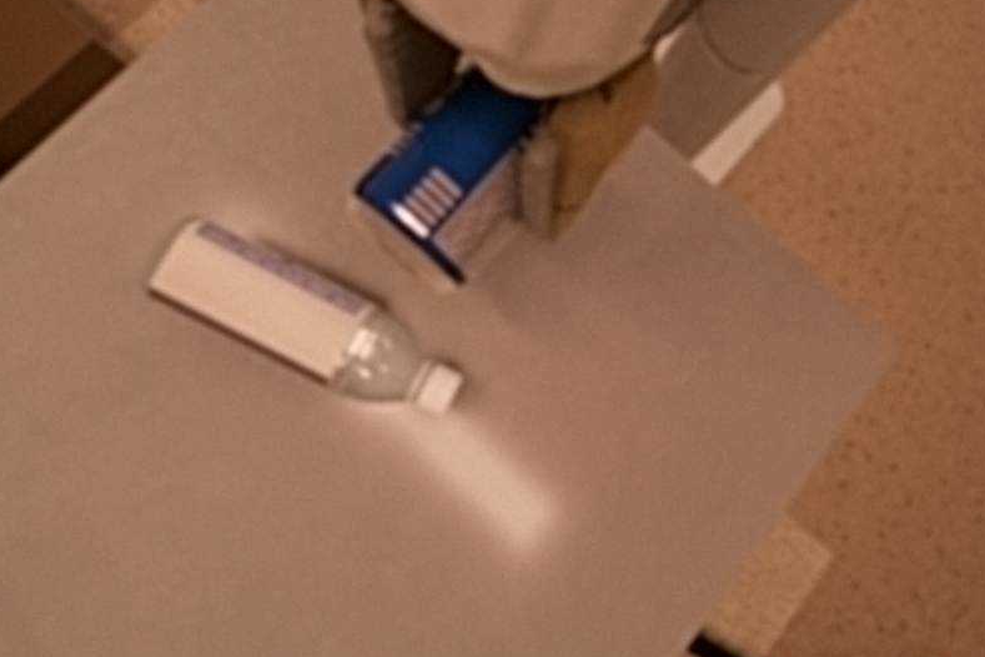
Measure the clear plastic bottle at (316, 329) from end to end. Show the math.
Actual size ≈ 17.6 cm
Edges: (156, 247), (425, 385)
Size in the image = √((425 − 156)² + (385 − 247)²) = 302 px
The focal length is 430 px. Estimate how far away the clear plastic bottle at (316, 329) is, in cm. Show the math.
Depth = focal length × actual size ÷ size in the image = 430 × 17.6 ÷ 302 = 25.1 cm
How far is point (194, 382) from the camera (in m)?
0.30
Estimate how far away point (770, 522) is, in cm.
32.1
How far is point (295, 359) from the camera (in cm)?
24.9
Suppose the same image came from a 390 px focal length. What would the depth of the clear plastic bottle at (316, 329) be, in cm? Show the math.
Depth = focal length × actual size ÷ size in the image = 390 × 17.6 ÷ 302 = 22.7 cm
